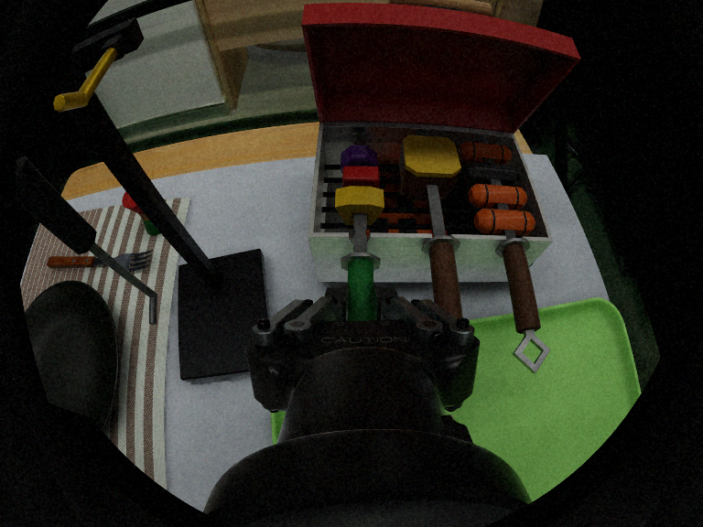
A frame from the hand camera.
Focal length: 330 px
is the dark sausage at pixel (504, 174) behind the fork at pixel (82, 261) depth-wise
Nope
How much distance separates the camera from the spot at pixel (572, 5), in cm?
Around 67.1 cm
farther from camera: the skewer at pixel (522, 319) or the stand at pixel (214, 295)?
The stand
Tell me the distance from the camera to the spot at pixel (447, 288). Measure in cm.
Around 22.0 cm
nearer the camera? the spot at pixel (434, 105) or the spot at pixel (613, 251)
The spot at pixel (434, 105)
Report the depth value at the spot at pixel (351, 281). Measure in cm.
Around 22.6 cm
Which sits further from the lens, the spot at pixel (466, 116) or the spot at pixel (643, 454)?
The spot at pixel (466, 116)
